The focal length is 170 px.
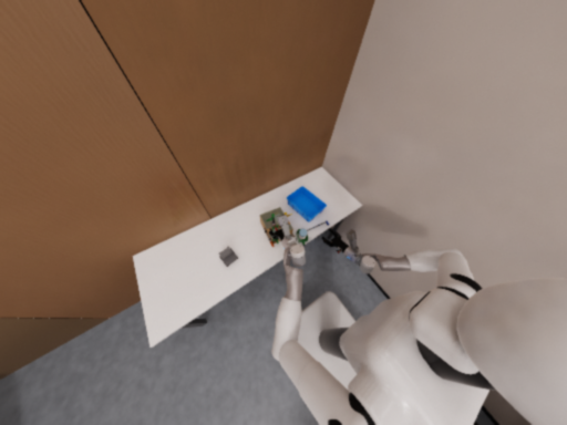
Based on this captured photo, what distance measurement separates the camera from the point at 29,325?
2.959 feet

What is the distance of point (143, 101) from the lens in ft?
1.724

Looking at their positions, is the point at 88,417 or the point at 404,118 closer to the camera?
the point at 404,118

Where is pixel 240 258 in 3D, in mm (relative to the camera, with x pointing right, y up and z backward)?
(-255, -275, -988)

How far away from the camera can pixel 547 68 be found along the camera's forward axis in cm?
46.4

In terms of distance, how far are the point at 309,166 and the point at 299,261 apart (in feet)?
2.944

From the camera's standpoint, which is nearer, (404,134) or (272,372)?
(404,134)

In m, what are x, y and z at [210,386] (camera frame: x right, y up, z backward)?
(-0.489, -1.175, -1.115)

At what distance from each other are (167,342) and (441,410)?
1591 mm

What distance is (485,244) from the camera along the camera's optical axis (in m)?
0.743

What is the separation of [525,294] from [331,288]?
1437 millimetres

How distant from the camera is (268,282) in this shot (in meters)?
1.491

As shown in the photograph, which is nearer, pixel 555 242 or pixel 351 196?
pixel 555 242

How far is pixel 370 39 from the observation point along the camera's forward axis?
0.780 m

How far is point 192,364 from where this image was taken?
3.837 feet

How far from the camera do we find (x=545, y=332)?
0.162 m

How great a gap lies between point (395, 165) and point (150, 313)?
150.1 cm
